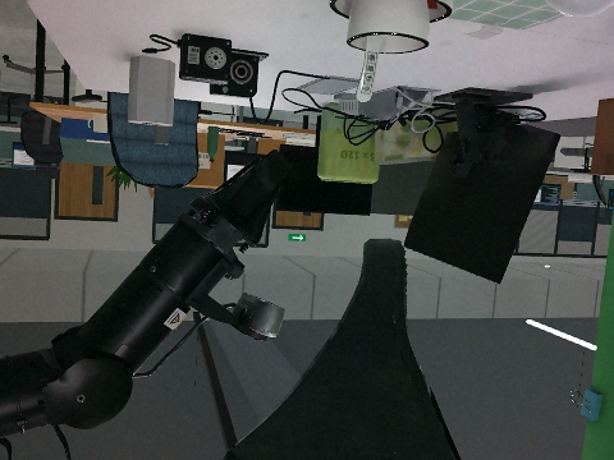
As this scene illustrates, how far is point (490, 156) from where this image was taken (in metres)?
1.35

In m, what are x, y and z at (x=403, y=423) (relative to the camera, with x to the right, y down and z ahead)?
(0.010, 0.020, 0.060)

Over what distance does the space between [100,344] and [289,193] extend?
5.382 feet

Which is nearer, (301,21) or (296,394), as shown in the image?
(296,394)

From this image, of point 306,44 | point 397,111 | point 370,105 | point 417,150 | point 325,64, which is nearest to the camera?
point 306,44

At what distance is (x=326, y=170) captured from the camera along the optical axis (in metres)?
1.78

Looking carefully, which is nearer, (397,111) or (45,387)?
(45,387)

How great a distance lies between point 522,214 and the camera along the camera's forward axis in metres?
1.20

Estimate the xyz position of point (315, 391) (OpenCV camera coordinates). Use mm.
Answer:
(1, 19, 68)

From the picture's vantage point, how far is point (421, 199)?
5.392 feet

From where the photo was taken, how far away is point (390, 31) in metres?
0.51

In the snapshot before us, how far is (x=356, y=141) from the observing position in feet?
5.87

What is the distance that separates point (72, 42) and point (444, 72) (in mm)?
728

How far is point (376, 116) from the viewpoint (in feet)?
4.86

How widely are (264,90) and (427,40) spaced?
3.737 feet

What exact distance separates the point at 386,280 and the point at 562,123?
1963mm

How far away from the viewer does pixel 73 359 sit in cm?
44.3
